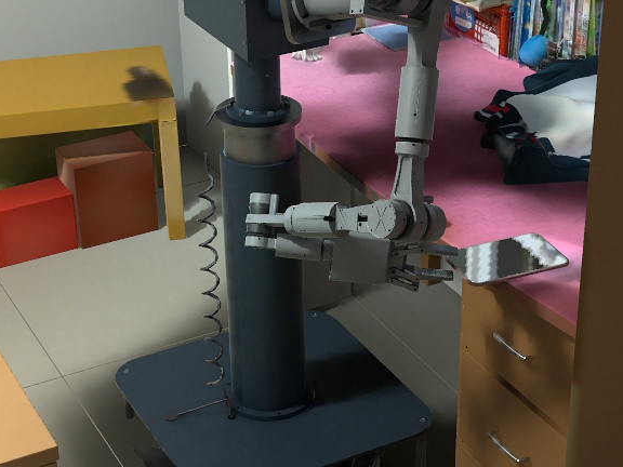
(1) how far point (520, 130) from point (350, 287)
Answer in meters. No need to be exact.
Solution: 1.1
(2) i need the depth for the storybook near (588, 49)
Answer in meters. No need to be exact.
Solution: 3.1
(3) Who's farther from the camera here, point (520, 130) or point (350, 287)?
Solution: point (350, 287)
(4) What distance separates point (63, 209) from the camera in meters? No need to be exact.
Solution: 4.0
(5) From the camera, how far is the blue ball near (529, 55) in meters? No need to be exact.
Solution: 3.2
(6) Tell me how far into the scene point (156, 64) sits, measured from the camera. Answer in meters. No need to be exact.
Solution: 4.1
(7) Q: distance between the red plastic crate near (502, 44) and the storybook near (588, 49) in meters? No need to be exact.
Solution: 0.2
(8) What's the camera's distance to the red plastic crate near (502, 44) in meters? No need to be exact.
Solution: 3.3
